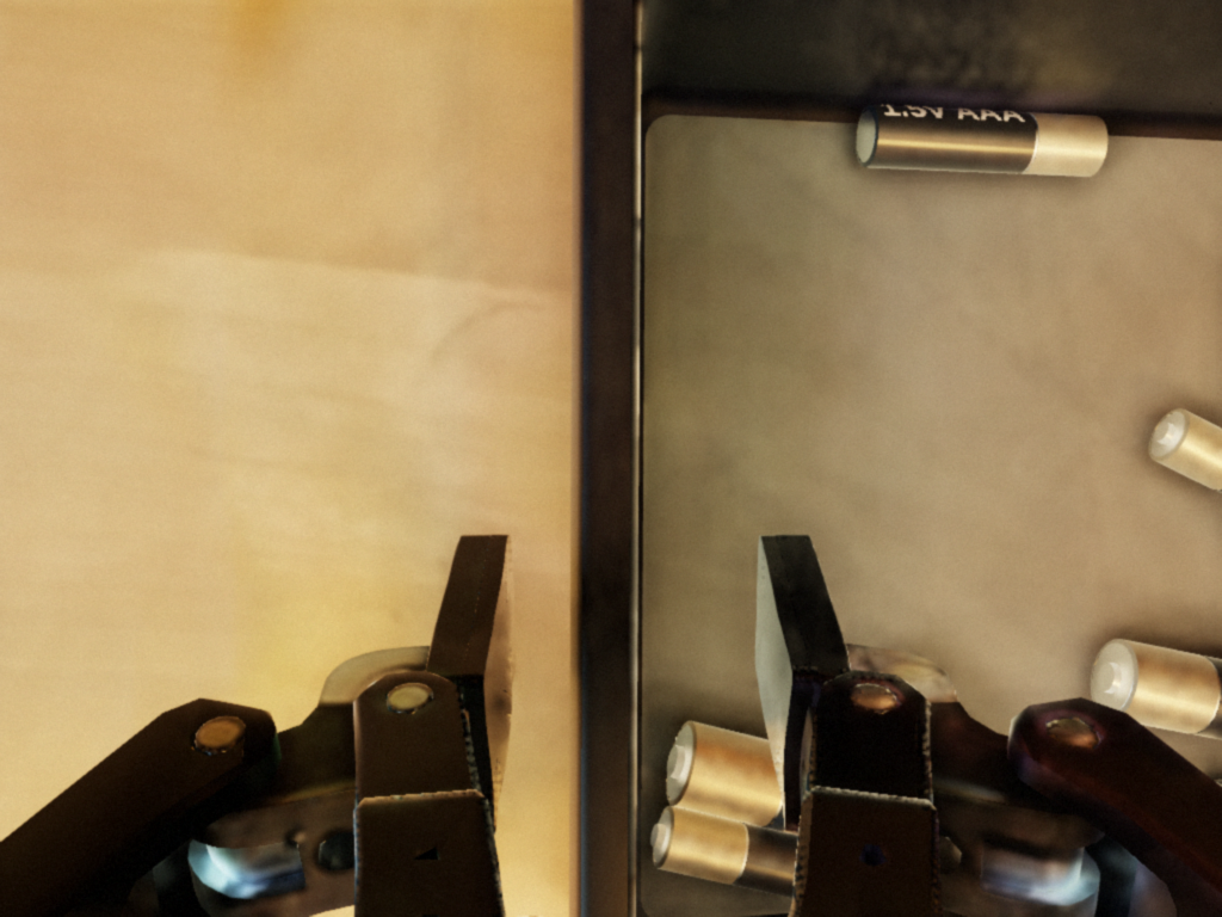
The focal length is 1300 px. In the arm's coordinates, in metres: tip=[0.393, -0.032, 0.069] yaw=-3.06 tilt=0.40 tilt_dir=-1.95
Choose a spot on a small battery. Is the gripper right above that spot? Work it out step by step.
Small battery: at (890, 139)
Where the gripper would land: (614, 585)
Error right in the image ≈ 0.049 m
Error up in the image ≈ 0.071 m
Image right, in the arm's axes = (cos(yaw), sin(yaw)) = (cos(-3.06), sin(-3.06)) = (-0.997, -0.082)
Image up, in the arm's axes = (-sin(yaw), cos(yaw)) = (0.082, -0.997)
Move = error right × image right + error up × image up = 0.049 × (-0.997, -0.082) + 0.071 × (0.082, -0.997) = (-0.043, -0.075) m
Goal = tip + move = (0.393, -0.032) + (-0.043, -0.075) = (0.350, -0.107) m
Distance to move = √((-0.043)² + (-0.075)²) = 0.086 m
Lined up (within 0.02 m)? 0.086 ≥ 0.02, so no
